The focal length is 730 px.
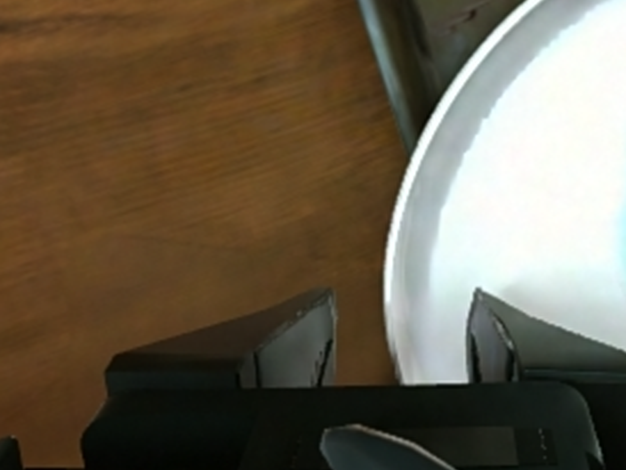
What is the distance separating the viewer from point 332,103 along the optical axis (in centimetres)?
20.3

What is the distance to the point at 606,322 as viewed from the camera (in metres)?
0.225

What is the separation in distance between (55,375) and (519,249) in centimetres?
14.2

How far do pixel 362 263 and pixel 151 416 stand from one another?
126 millimetres

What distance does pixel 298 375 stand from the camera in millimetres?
145

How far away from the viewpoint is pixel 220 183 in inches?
8.32

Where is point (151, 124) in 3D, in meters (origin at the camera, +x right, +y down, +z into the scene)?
(-0.043, -0.031, 0.202)

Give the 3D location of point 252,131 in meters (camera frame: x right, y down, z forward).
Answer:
(-0.016, -0.029, 0.205)

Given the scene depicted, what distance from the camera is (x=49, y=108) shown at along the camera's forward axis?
0.650 ft

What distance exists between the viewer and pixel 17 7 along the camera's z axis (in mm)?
186

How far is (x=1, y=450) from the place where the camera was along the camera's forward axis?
0.338ft

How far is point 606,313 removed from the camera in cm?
22.4

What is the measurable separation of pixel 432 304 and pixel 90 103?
0.354ft

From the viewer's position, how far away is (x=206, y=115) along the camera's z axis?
7.95 inches

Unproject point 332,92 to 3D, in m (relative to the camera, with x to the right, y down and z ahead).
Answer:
(0.006, -0.040, 0.201)
